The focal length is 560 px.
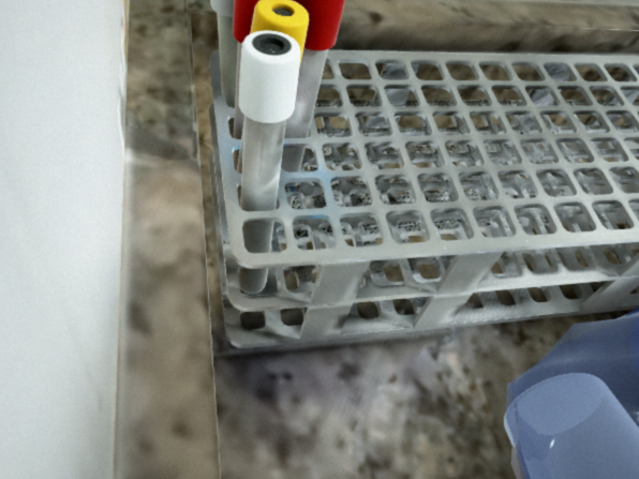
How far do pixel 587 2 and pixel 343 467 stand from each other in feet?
0.812

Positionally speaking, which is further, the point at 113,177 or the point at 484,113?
the point at 484,113

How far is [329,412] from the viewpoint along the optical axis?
0.701ft

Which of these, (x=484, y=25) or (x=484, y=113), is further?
(x=484, y=25)

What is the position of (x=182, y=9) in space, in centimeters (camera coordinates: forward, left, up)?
(22.3, 5.4, 9.1)

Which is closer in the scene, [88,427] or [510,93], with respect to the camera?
[88,427]

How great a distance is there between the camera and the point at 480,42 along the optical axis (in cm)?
26.3

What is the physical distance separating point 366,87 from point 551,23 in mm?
102

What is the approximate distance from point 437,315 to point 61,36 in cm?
17.7

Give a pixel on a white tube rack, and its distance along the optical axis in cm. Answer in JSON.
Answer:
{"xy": [517, 184], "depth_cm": 25.1}

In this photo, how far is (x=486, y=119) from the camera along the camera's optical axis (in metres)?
0.274

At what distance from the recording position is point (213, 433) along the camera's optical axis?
0.432 ft

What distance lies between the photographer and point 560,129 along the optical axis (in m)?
0.279

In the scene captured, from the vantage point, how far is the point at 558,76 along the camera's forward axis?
0.900ft

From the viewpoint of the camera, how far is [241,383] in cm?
21.5

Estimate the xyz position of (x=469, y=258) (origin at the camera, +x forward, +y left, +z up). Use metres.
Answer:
(0.194, -0.051, -0.007)

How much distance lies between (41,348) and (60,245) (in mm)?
18

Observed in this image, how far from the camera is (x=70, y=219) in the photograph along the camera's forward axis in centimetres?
9.0
